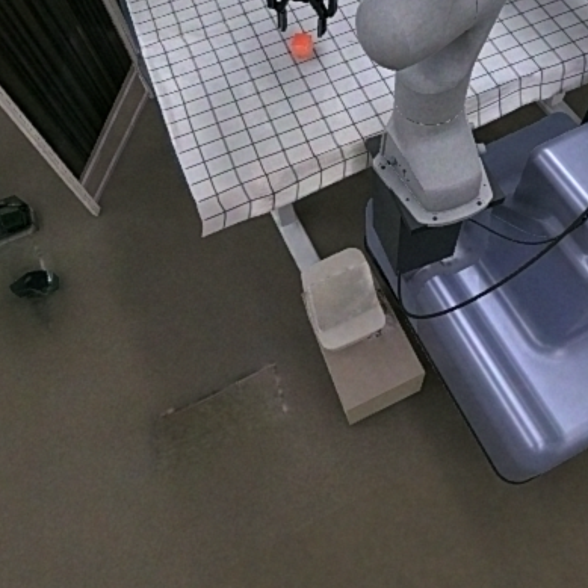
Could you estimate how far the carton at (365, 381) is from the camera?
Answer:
1389 millimetres.
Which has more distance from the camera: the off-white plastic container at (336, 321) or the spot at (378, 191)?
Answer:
The off-white plastic container at (336, 321).
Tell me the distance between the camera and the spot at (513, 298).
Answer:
1208 millimetres.
